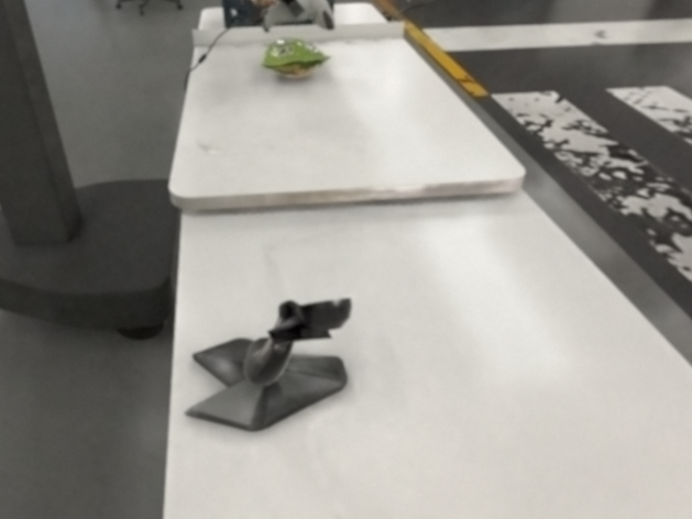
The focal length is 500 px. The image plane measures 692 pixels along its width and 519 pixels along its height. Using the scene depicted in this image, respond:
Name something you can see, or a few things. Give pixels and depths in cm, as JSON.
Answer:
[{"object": "green snack bag", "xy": [289, 54], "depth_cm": 107.7}, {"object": "white barcode scanner", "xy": [271, 14], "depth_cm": 104.2}, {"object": "black scanner stand", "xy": [250, 373], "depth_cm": 49.6}]

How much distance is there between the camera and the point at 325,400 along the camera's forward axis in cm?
55.3

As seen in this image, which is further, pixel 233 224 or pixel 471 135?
pixel 471 135

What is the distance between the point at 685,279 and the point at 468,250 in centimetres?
146.9

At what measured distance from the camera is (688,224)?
2.123 meters

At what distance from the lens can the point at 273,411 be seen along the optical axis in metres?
0.521

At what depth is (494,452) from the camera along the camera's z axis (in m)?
0.529

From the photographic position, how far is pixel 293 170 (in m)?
0.829

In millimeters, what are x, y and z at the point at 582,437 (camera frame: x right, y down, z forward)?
(233, 176, 552)

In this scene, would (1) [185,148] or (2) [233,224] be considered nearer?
(2) [233,224]

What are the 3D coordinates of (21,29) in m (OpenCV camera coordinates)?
(-0.756, -0.537, 1.027)

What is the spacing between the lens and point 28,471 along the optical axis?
115.1 centimetres

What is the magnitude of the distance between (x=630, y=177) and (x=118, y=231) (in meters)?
2.195

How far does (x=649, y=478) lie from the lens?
526mm

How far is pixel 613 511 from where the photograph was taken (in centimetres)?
49.9

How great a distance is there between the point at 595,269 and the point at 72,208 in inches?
51.74

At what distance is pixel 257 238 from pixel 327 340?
0.222m

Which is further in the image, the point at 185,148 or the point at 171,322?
the point at 171,322
